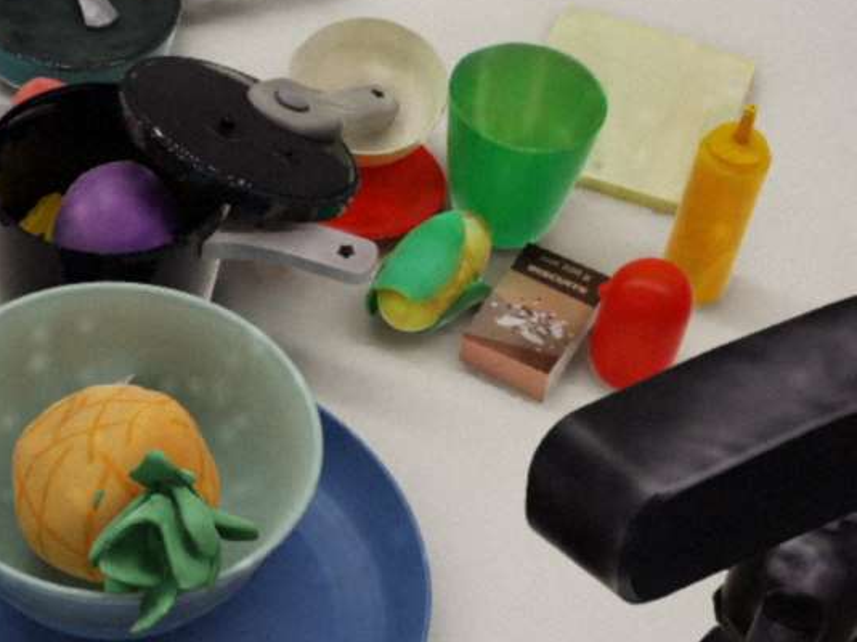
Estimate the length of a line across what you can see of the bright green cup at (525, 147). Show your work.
Physical span ≈ 7.0 cm
Endpoints: (447, 114), (581, 171)
Span in pixels = √((581 - 447)² + (171 - 114)²) = 146 px
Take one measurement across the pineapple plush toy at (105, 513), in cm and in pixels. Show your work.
Physical span ≈ 8.2 cm
Endpoints: (37, 554), (209, 452)
Span in pixels = √((209 - 37)² + (554 - 452)²) = 200 px
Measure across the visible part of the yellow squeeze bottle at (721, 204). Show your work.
Physical span ≈ 3.4 cm
Endpoints: (683, 192), (752, 215)
Span in pixels = √((752 - 683)² + (215 - 192)²) = 73 px
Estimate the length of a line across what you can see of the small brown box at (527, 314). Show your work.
Physical span ≈ 4.8 cm
Endpoints: (492, 292), (578, 346)
Span in pixels = √((578 - 492)² + (346 - 292)²) = 102 px
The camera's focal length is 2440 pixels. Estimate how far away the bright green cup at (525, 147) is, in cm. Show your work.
Depth = focal length · physical span / span in pixels = 2440 · 7.0 / 146 = 117.0 cm
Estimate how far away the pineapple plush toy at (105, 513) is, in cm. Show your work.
Depth = focal length · physical span / span in pixels = 2440 · 8.2 / 200 = 100.0 cm
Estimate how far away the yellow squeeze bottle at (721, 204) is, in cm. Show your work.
Depth = focal length · physical span / span in pixels = 2440 · 3.4 / 73 = 113.6 cm
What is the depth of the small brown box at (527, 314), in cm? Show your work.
Depth = focal length · physical span / span in pixels = 2440 · 4.8 / 102 = 114.8 cm
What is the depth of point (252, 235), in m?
1.10
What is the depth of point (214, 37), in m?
1.30
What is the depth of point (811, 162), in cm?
127.0
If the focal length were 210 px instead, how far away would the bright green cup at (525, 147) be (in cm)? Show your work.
Depth = focal length · physical span / span in pixels = 210 · 7.0 / 146 = 10.1 cm
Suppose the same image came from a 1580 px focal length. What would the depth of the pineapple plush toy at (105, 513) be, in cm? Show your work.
Depth = focal length · physical span / span in pixels = 1580 · 8.2 / 200 = 64.8 cm
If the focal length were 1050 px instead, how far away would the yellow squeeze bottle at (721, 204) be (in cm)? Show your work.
Depth = focal length · physical span / span in pixels = 1050 · 3.4 / 73 = 48.9 cm
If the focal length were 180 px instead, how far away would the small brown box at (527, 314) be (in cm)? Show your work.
Depth = focal length · physical span / span in pixels = 180 · 4.8 / 102 = 8.5 cm
